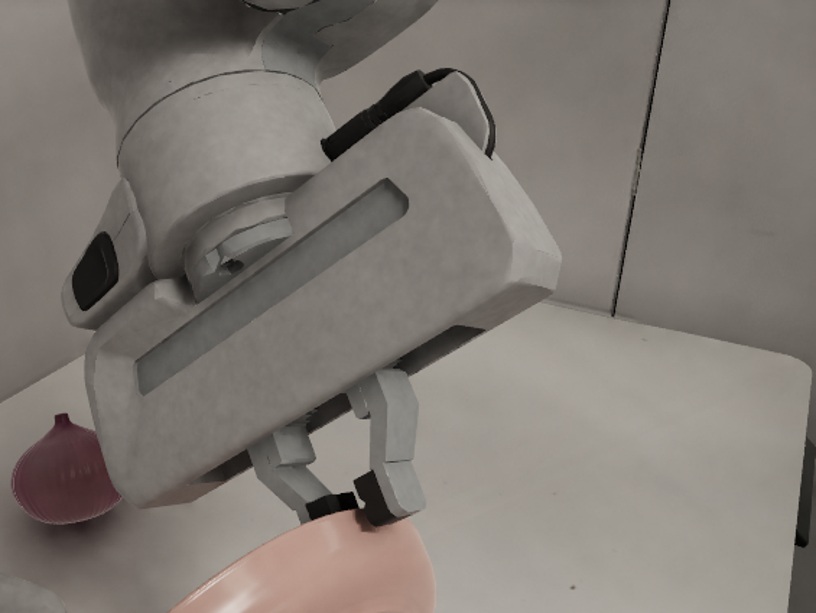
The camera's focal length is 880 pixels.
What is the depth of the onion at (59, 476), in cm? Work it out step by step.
Real span ≈ 6.0 cm
Edge pixels: (43, 436), (78, 521)
Span in the image = √((78 - 43)² + (521 - 436)²) = 92 px
Depth = focal length × real span / span in the image = 880 × 6.0 / 92 = 57.4 cm
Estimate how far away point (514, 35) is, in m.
0.83
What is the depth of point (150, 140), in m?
0.32
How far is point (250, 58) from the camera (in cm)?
32.5
